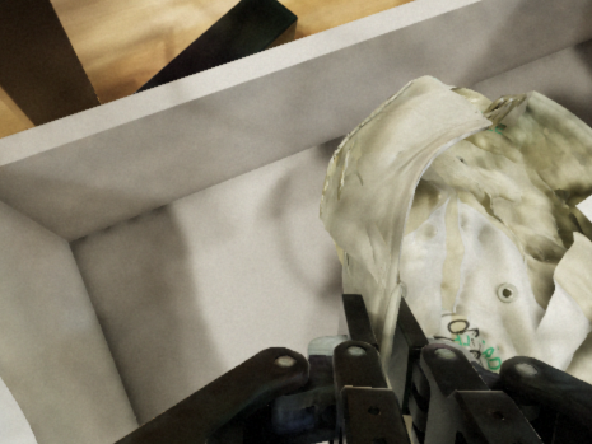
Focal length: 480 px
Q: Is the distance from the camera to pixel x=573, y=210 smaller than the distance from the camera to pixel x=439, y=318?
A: nope
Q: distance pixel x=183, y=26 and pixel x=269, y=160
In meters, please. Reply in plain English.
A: The Euclidean distance from pixel x=183, y=26 to pixel x=269, y=160 measures 0.519 metres.
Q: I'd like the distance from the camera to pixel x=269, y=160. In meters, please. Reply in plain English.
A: Seen from the camera, pixel x=269, y=160 lies at a depth of 0.327 metres.
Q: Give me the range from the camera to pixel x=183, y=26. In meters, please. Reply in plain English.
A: The z-distance from the camera to pixel x=183, y=26 is 0.749 metres.
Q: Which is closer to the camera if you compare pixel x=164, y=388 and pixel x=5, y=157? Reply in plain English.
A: Weighing pixel x=164, y=388 against pixel x=5, y=157 for camera distance, the nearer is pixel x=5, y=157.
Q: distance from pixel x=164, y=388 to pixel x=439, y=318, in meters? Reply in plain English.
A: The distance separating pixel x=164, y=388 and pixel x=439, y=318 is roughly 0.170 metres.
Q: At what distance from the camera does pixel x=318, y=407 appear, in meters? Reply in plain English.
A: Measured from the camera, pixel x=318, y=407 is 0.117 metres away.
